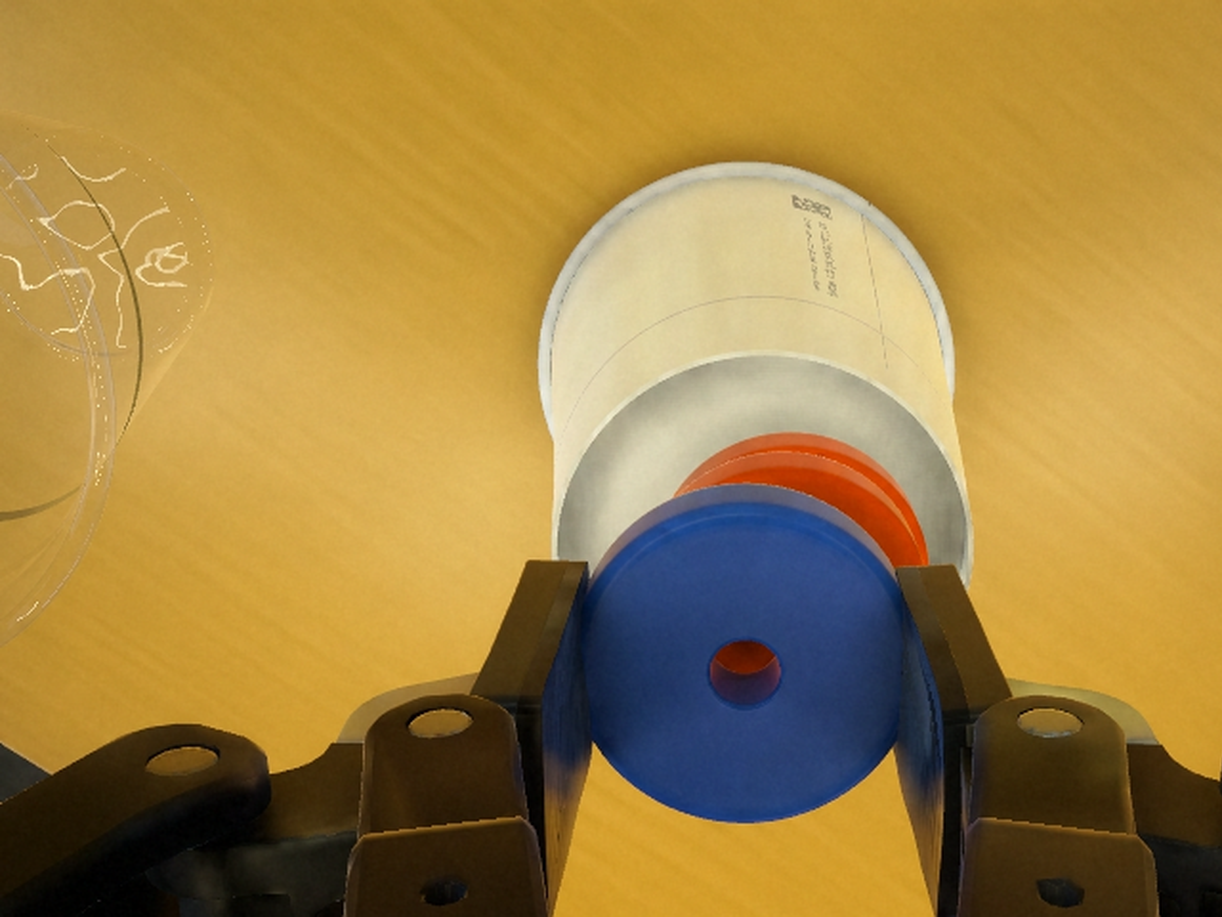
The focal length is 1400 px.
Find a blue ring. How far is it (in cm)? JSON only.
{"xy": [715, 574], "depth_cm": 14.6}
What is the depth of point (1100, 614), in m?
0.320
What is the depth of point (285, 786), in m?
0.113
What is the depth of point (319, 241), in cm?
29.2
